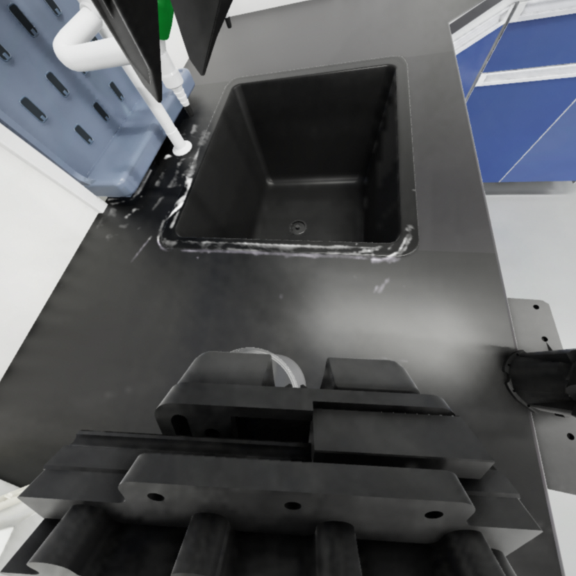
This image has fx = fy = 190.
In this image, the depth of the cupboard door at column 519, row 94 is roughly 784 millimetres.
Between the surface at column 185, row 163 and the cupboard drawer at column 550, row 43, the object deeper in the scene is the cupboard drawer at column 550, row 43.
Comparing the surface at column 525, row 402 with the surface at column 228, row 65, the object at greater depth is the surface at column 228, row 65.
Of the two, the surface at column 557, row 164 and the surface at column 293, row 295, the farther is the surface at column 557, row 164.
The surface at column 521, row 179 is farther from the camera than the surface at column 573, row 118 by 230 millimetres.
